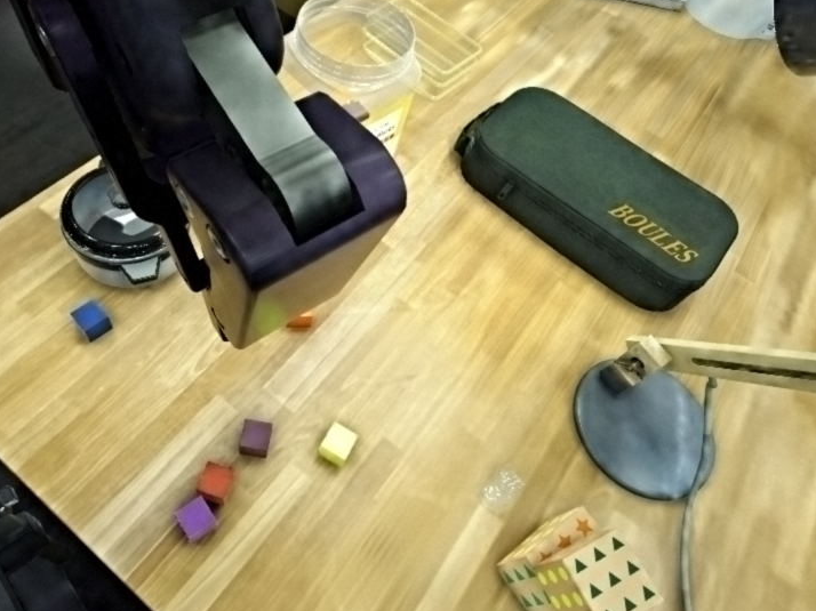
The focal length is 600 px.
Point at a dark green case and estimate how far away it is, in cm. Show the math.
Location: (671, 218)
Edge pixels: (473, 120), (713, 274)
Size in the image = √((713 - 473)² + (274 - 120)²) = 285 px
Real size ≈ 31.9 cm
Depth = focal length × real size / size in the image = 600 × 31.9 / 285 = 67.2 cm
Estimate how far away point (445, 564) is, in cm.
52.4
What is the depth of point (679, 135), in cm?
87.5
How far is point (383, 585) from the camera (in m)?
0.508
